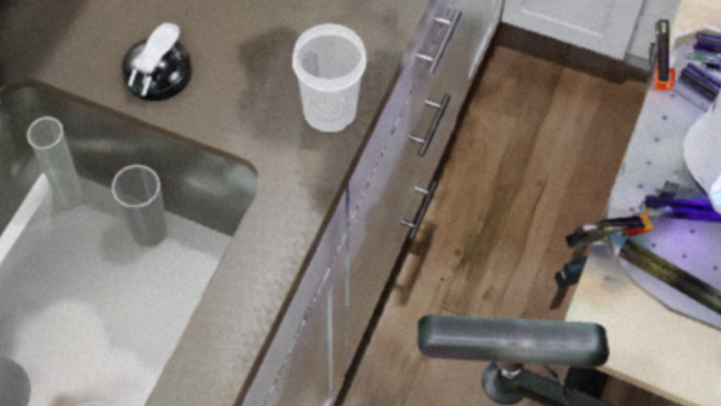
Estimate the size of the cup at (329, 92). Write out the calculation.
Actual size ≈ 14.6 cm
Edge pixels: (329, 24), (329, 131)
Apparent size = 131 - 24 = 107 px
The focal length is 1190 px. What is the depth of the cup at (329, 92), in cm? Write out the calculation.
Depth = focal length * actual size / apparent size = 1190 * 14.6 / 107 = 162.4 cm
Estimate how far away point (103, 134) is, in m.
1.69
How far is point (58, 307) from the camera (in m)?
1.71
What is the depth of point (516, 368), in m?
1.15
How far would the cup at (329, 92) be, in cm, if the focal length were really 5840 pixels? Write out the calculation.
Depth = focal length * actual size / apparent size = 5840 * 14.6 / 107 = 796.9 cm
